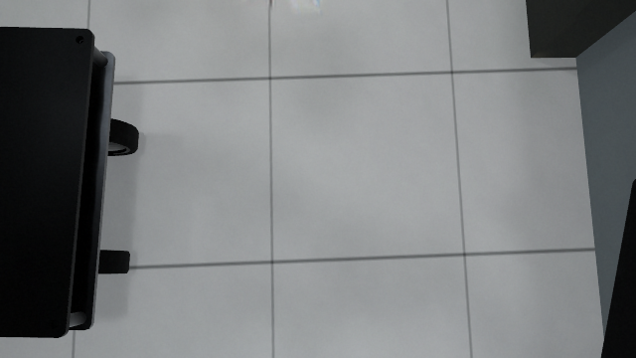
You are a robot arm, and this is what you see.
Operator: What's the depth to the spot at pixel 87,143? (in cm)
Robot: 89.4 centimeters
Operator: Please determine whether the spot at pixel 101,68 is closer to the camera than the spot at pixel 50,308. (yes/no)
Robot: No
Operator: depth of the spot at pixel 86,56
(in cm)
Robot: 82.4 centimeters
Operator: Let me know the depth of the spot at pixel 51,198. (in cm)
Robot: 78.8 centimeters
